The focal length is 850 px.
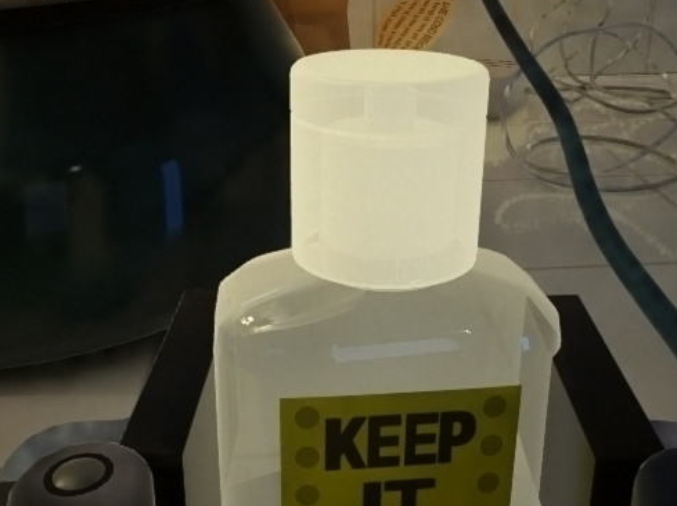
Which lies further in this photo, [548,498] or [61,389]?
[61,389]

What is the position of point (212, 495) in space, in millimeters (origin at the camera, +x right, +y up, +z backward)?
(-15, -29, -101)

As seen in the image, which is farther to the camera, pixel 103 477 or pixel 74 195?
pixel 74 195

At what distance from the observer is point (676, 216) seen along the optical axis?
38.4 cm

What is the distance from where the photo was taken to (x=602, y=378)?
9.6 centimetres

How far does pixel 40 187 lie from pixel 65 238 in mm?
17

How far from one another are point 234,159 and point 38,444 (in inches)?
7.79

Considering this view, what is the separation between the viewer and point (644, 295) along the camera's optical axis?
0.223 meters

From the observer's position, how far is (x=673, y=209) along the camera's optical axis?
392 mm

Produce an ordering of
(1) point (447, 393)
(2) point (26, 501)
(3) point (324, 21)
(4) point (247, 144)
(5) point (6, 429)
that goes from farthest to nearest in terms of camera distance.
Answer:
(3) point (324, 21) > (4) point (247, 144) > (5) point (6, 429) > (1) point (447, 393) > (2) point (26, 501)

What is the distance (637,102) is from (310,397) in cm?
55.3

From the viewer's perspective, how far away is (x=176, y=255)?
0.270 metres

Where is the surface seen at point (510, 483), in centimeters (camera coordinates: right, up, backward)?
(2.1, -2.8, -10.2)

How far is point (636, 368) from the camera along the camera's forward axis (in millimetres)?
263

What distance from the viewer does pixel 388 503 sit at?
10.1 centimetres

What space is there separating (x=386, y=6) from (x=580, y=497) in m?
0.598

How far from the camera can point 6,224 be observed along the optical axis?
247mm
